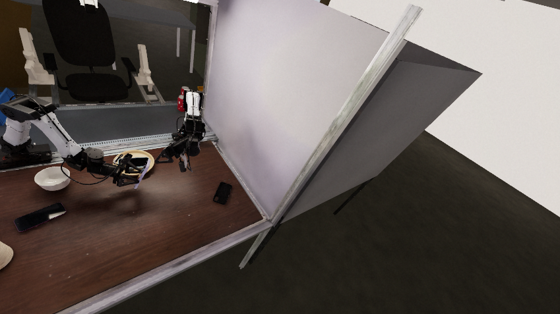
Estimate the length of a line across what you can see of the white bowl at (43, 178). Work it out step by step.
Physical span ≈ 12.0 cm
Edge pixels: (43, 169), (59, 189)
Span in the image = sqrt((59 - 43)^2 + (189 - 169)^2) = 26 px
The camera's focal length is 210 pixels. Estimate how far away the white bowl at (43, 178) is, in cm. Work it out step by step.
Depth = focal length * physical span / span in the image = 210 * 12.0 / 26 = 96.9 cm
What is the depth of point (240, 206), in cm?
116.8
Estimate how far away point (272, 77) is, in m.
0.96
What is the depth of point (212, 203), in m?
1.13
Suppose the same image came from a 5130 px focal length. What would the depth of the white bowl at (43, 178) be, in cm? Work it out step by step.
Depth = focal length * physical span / span in the image = 5130 * 12.0 / 26 = 2367.7 cm
